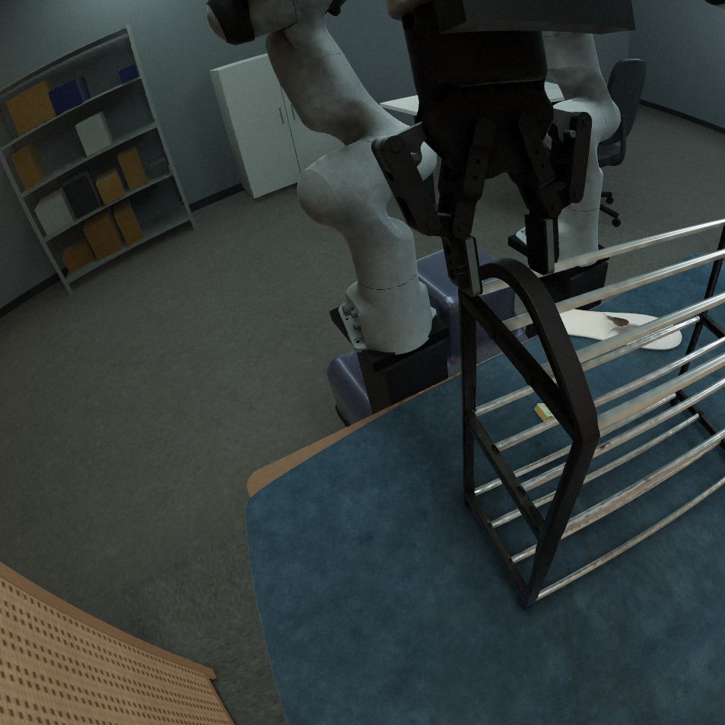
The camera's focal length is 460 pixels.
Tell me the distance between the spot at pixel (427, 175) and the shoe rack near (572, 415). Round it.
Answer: 56 centimeters.
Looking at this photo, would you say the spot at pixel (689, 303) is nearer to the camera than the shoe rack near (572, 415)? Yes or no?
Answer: No.
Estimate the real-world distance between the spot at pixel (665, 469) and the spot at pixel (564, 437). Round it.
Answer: 28 centimeters.
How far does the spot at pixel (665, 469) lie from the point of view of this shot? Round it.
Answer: 40 centimeters.
